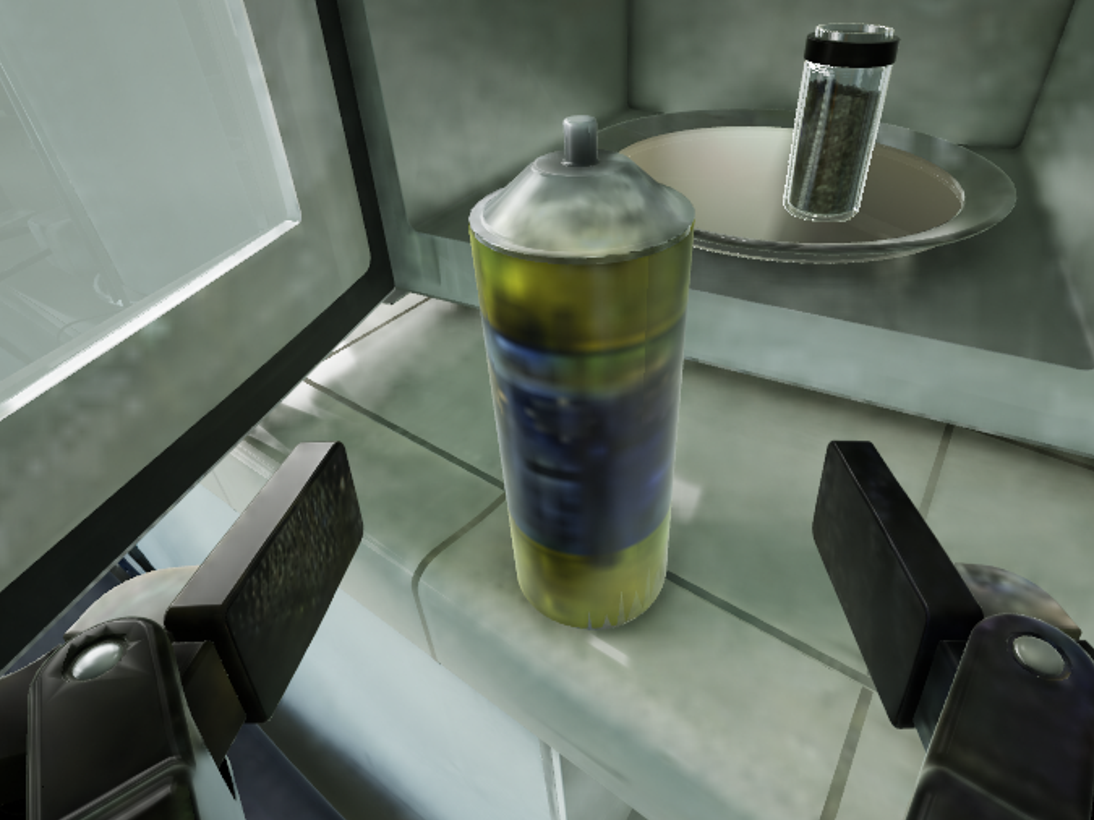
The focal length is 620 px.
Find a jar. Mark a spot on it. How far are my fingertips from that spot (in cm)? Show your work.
Where the fingertips would meet: pixel (588, 449), depth ~ 12.1 cm
Jar: pixel (838, 182), depth ~ 33.2 cm
Ahead = object depth - fingertip depth = 33.2 - 12.1 = 21.1 cm
Right of the fingertips ~ 12.5 cm
Down from the fingertips ~ -11.3 cm
Total distance = sqrt(ahead**2 + right**2 + down**2) = sqrt(21.1**2 + 12.5**2 + (-11.3)**2) = 27.0 cm
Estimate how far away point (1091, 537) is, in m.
0.253
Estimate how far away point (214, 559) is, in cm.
8.1
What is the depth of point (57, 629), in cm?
56.6
